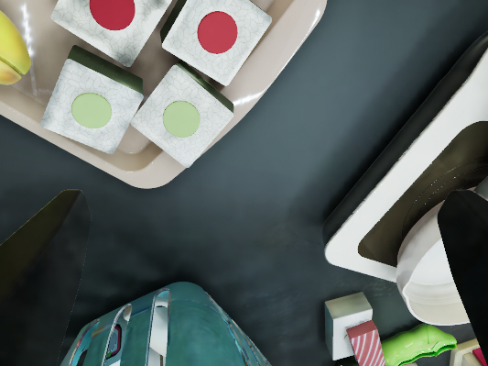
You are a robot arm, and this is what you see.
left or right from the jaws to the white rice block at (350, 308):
Right
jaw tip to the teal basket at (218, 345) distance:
6.7 inches
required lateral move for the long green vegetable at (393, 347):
Right
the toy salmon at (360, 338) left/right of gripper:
Right
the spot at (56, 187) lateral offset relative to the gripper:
4.4 inches left
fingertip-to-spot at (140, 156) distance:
5.6 inches
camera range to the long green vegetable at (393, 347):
15.4 inches
